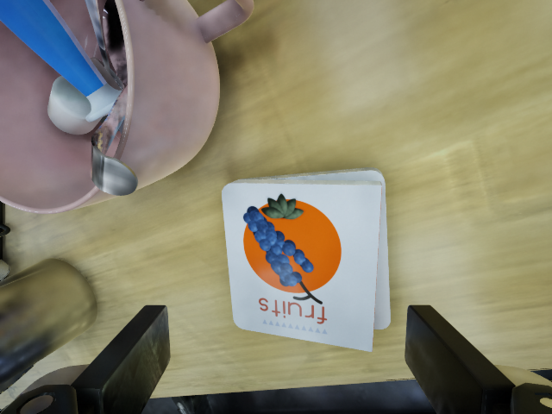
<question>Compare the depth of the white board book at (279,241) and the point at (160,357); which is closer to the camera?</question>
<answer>The point at (160,357)</answer>
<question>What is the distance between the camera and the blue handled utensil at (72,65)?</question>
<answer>13.9 cm</answer>
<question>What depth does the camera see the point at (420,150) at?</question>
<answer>15.7 cm</answer>
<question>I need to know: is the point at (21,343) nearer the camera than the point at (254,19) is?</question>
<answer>No</answer>
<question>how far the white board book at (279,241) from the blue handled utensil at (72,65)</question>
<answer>13.8 cm</answer>
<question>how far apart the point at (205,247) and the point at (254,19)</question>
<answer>15.3 cm</answer>
